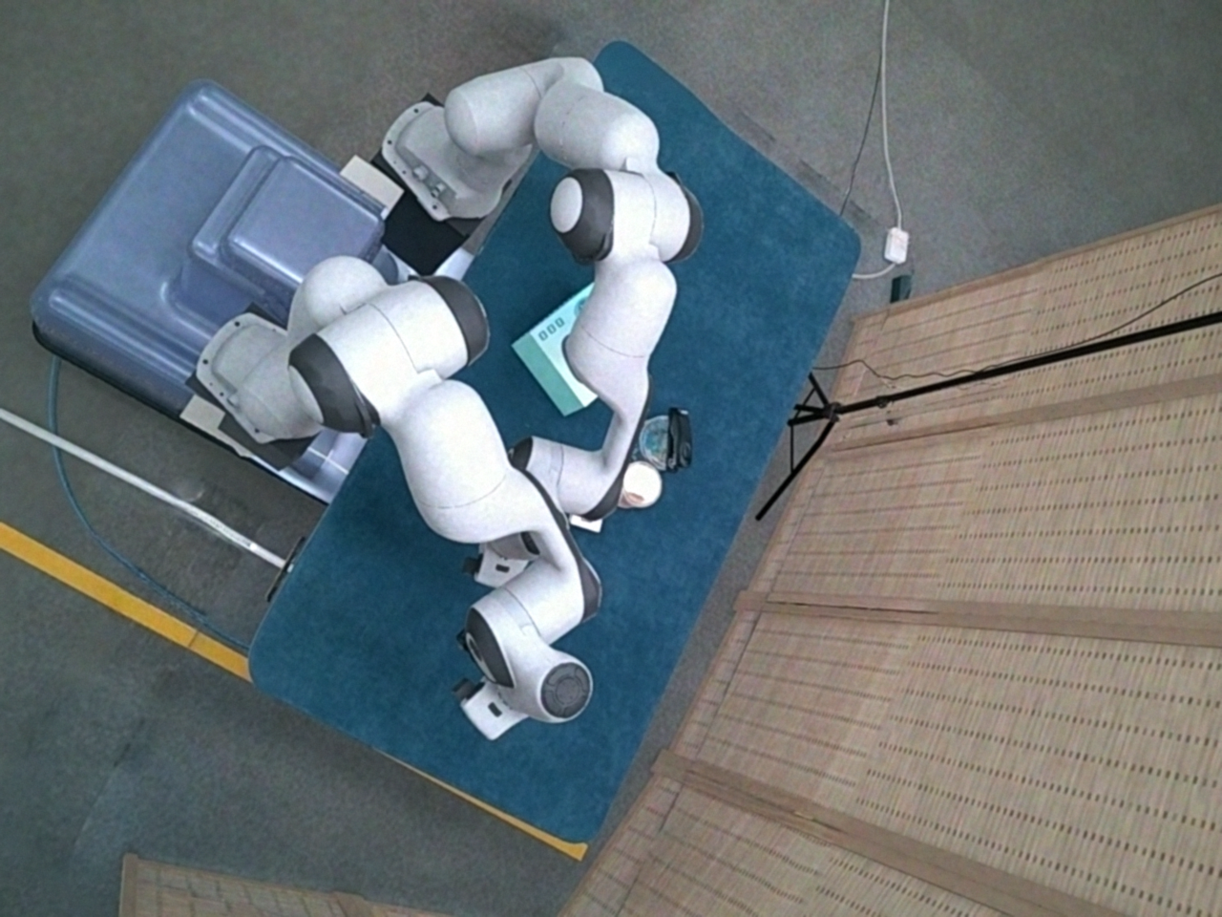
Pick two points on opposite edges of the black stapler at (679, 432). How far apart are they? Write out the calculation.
True size: about 11.7 cm
Opposite edges: (678, 469), (681, 409)
Size in the image = sqrt((681 - 678)^2 + (469 - 409)^2) = 60 px
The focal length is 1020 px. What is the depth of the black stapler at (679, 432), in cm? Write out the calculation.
Distance from the camera = focal length * true size / size in the image = 1020 * 11.7 / 60 = 198.9 cm
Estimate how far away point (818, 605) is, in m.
2.49
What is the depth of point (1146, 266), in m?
2.10
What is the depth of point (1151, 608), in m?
1.71
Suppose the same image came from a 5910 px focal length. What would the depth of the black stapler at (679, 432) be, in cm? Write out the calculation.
Distance from the camera = focal length * true size / size in the image = 5910 * 11.7 / 60 = 1152.5 cm
